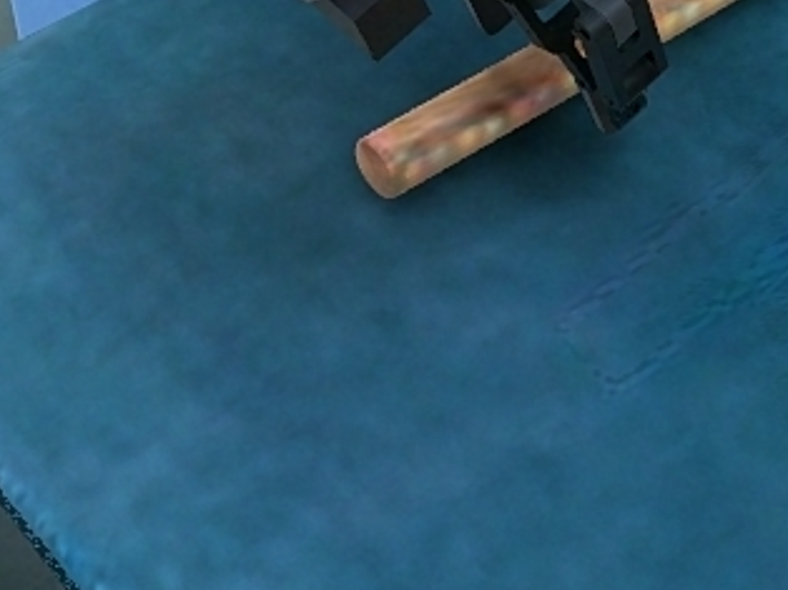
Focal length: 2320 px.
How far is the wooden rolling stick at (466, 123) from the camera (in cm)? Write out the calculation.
Physical span ≈ 2.6 cm
Opposite edges: (448, 90), (480, 148)
Apparent span = √((480 - 448)² + (148 - 90)²) = 66 px
Depth = focal length · physical span / apparent span = 2320 · 2.6 / 66 = 91.4 cm
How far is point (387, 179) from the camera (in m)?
0.89
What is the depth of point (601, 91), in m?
0.85
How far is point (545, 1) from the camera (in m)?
0.83
